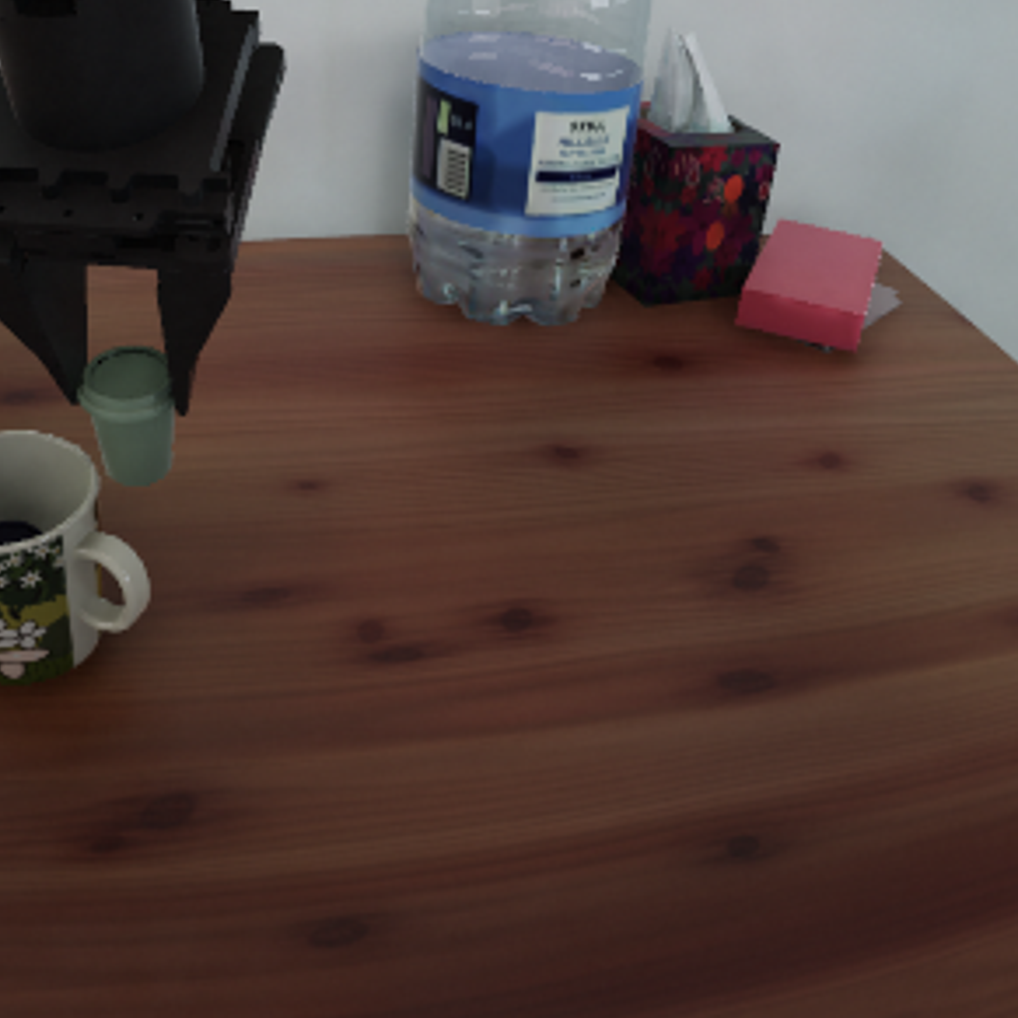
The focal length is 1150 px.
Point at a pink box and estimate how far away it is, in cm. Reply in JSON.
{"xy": [823, 267], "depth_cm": 76.2}
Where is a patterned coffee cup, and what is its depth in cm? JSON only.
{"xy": [43, 592], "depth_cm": 43.2}
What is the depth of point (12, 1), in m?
0.261
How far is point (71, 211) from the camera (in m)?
0.303
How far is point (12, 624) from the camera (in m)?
0.436
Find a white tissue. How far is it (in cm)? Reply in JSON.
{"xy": [690, 110], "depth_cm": 74.3}
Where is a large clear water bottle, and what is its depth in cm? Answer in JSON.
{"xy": [540, 33], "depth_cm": 61.9}
